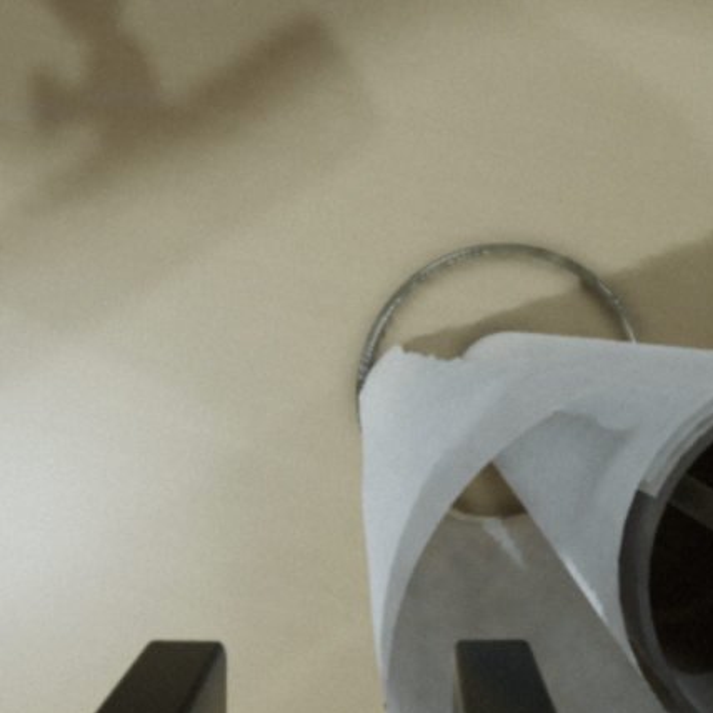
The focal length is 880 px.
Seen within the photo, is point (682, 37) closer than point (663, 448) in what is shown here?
No

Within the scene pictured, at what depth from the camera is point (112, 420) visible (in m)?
0.39

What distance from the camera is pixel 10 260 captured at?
0.39 metres

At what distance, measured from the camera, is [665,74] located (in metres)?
0.37

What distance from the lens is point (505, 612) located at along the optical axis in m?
0.25

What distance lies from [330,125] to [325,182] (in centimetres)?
2.5

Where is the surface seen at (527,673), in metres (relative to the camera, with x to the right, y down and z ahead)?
(0.014, 0.026, 0.074)

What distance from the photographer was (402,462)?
0.15m

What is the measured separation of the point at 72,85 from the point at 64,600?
0.22 m

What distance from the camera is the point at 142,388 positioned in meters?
0.39

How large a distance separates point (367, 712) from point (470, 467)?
0.31 m

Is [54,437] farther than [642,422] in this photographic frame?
Yes

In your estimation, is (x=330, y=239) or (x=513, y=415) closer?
(x=513, y=415)

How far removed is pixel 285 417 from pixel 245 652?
0.10m

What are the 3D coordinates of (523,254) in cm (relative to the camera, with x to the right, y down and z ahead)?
(7.2, -4.4, 37.5)

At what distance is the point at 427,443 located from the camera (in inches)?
5.54

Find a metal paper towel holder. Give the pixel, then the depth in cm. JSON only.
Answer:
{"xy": [623, 315], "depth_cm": 37.2}

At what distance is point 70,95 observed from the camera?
1.270 feet
